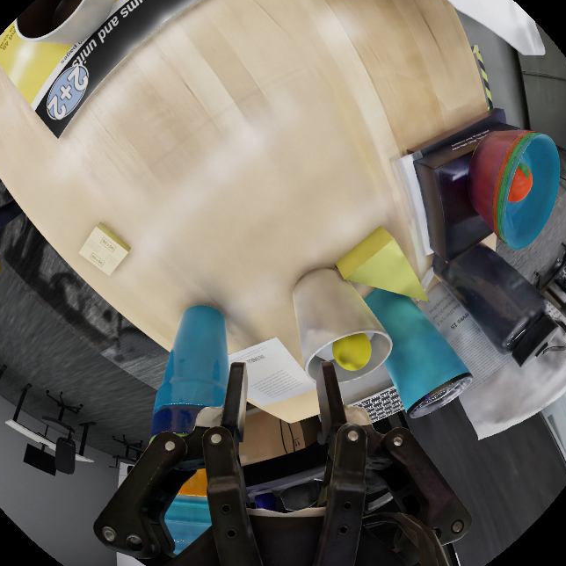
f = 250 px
depth from camera for the maroon bowl near column 482, row 165
Report lengths in millimetres. Answer in JSON. Answer: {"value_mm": 162}
How far is the spot at pixel column 341, row 172 from where the picture was taken in millimetres? Answer in JSON. Answer: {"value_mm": 237}
Judge whether the blue bowl near column 516, row 228 lies more than 140 mm away from the camera. Answer in JSON. Answer: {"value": true}
